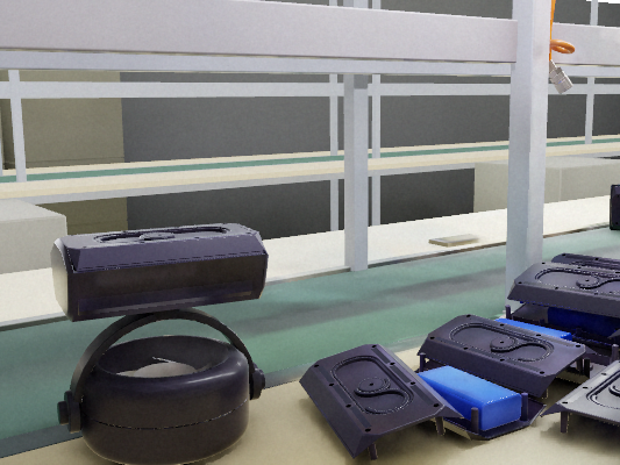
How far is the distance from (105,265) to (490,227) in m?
1.446

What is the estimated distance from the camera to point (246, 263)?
0.689 meters

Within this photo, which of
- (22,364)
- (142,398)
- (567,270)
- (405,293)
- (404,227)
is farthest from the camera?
(404,227)

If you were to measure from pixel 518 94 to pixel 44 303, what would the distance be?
79.7 centimetres

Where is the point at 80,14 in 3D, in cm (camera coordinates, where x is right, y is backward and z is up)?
(-21.8, -73.0, 20.8)

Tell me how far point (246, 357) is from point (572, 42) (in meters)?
0.735

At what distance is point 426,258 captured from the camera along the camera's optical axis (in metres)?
1.562

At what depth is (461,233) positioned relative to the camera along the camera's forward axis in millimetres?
1860

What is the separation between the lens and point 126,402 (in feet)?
2.139

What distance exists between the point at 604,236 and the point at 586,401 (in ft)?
3.802

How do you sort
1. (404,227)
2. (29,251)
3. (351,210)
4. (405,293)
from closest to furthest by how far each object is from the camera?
(405,293) → (351,210) → (404,227) → (29,251)

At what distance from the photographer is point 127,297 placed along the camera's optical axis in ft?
2.140

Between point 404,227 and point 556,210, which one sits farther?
point 556,210

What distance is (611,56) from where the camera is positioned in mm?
1217

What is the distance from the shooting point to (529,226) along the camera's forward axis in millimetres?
1108

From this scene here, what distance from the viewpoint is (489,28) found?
3.451 feet

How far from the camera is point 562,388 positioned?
2.771 feet

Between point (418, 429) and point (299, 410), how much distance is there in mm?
124

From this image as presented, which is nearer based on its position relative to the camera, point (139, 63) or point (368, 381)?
point (368, 381)

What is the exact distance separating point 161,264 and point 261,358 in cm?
33.6

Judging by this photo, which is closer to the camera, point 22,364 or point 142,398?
point 142,398

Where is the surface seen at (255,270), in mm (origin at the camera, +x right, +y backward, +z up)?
(-50, -697, -34)

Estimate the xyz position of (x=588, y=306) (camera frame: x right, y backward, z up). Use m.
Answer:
(0.334, -0.932, -0.089)
